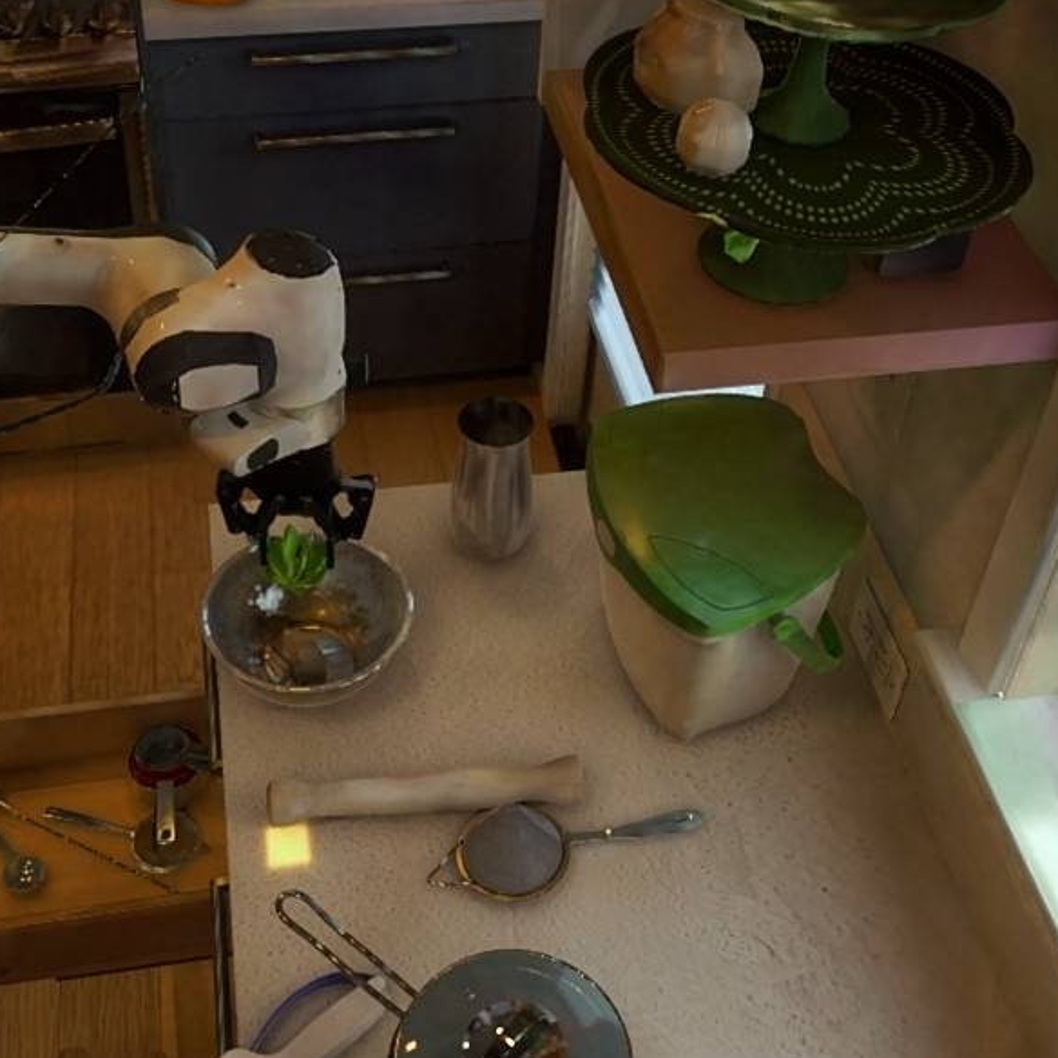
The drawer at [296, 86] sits 2.6 meters from the camera.
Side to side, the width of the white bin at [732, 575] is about 0.3 meters.
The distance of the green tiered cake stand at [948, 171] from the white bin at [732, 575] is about 0.4 meters.
